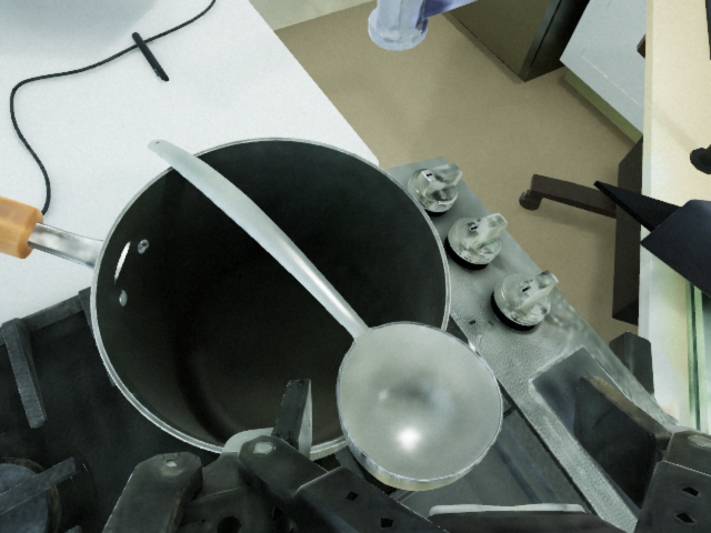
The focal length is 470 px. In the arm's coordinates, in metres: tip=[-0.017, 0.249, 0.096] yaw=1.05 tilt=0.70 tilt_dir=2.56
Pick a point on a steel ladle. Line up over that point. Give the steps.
Steel ladle: at (413, 392)
Going straight down, the gripper lands at: (407, 422)
Gap right in the image: about 0.003 m
Gap up in the image: about 0.013 m
Image right, in the arm's axes = (cos(yaw), sin(yaw)) = (cos(1.05), sin(1.05)) = (0.498, 0.867)
Image up, in the arm's axes = (-sin(yaw), cos(yaw)) = (-0.867, 0.498)
Move = gap right * image right + gap up * image up = 0.003 * (0.498, 0.867) + 0.013 * (-0.867, 0.498) = (-0.010, 0.009) m
New position = tip + move = (-0.017, 0.249) + (-0.010, 0.009) = (-0.027, 0.258) m
Length of the move = sqrt((-0.010)^2 + 0.009^2) = 0.013 m
Already lined up (within 0.02 m)? 0.013 < 0.02, so yes
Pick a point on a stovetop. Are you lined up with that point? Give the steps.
Stovetop: at (17, 335)
Going straight down, the gripper lands at: (407, 422)
Gap right in the image: about -0.271 m
Gap up in the image: about 0.091 m
Image right, in the arm's axes = (cos(yaw), sin(yaw)) = (cos(1.05), sin(1.05)) = (0.498, 0.867)
Image up, in the arm's axes = (-sin(yaw), cos(yaw)) = (-0.867, 0.498)
Move = gap right * image right + gap up * image up = -0.271 * (0.498, 0.867) + 0.091 * (-0.867, 0.498) = (-0.214, -0.190) m
New position = tip + move = (-0.017, 0.249) + (-0.214, -0.190) = (-0.231, 0.059) m
Length of the move = sqrt((-0.214)^2 + (-0.190)^2) = 0.286 m
Lined up (within 0.02 m)? 0.286 >= 0.02, so no
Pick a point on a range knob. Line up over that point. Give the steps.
Range knob: at (430, 183)
Going straight down, the gripper lands at: (407, 422)
Gap right in the image: about 0.061 m
Gap up in the image: about 0.247 m
Image right, in the arm's axes = (cos(yaw), sin(yaw)) = (cos(1.05), sin(1.05)) = (0.498, 0.867)
Image up, in the arm's axes = (-sin(yaw), cos(yaw)) = (-0.867, 0.498)
Move = gap right * image right + gap up * image up = 0.061 * (0.498, 0.867) + 0.247 * (-0.867, 0.498) = (-0.184, 0.176) m
New position = tip + move = (-0.017, 0.249) + (-0.184, 0.176) = (-0.201, 0.425) m
Length of the move = sqrt((-0.184)^2 + 0.176^2) = 0.255 m
Already lined up (within 0.02 m)? 0.255 >= 0.02, so no
